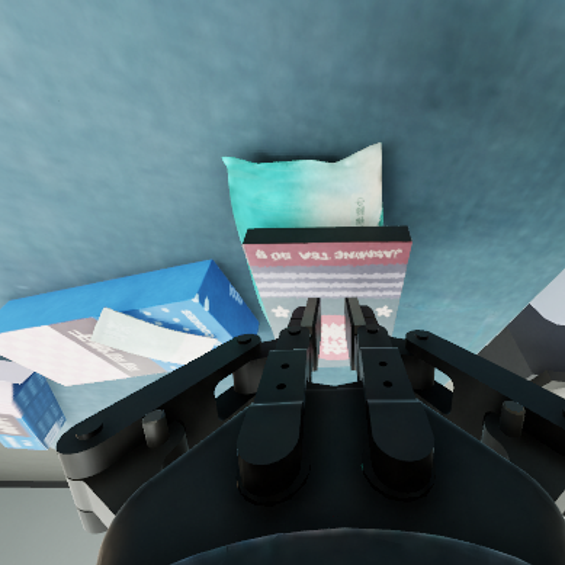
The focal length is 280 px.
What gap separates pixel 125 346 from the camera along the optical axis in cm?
27.6

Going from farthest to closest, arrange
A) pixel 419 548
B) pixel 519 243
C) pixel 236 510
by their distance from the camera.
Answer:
pixel 519 243
pixel 236 510
pixel 419 548

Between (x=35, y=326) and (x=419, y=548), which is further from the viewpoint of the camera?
(x=35, y=326)

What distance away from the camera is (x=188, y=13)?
0.455ft

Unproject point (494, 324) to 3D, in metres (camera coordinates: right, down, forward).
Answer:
(0.246, 0.044, 0.277)

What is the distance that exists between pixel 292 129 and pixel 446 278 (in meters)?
0.185

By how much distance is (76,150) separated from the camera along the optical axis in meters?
0.203

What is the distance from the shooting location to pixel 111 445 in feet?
0.255

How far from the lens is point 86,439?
0.078 m

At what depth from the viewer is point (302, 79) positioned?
0.483 ft

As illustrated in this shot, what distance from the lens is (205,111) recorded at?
170 millimetres

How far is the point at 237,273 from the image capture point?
10.54 inches

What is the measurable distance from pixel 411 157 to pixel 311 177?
6.9cm

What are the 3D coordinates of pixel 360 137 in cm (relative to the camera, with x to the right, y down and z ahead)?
(5.3, -9.2, 16.2)

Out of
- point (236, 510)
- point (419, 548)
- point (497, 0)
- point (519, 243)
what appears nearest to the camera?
point (419, 548)

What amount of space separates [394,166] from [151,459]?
0.610 feet

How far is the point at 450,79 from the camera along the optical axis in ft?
0.431

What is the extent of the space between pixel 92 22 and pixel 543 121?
24.6 centimetres

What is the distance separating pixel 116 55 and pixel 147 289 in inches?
6.22

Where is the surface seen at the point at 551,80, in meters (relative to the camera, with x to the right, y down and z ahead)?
(0.150, -0.113, 0.121)

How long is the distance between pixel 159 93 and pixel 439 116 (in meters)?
0.159

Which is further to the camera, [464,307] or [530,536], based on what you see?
[464,307]

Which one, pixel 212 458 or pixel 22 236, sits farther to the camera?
pixel 22 236
